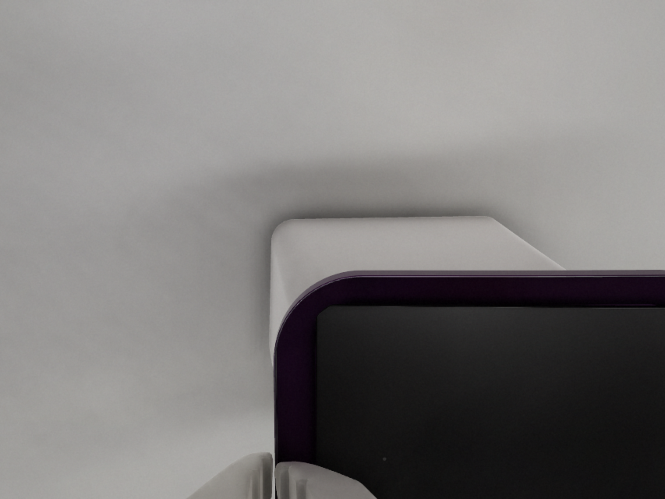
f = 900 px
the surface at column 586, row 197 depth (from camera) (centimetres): 33.0
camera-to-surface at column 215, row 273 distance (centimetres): 31.2
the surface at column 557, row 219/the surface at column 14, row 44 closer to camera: surface at column 14, row 44
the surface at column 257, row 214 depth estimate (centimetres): 30.8
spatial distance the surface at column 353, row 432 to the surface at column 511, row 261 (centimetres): 8.5
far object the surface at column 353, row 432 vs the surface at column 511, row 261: surface at column 511, row 261
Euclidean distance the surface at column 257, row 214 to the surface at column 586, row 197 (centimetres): 12.0
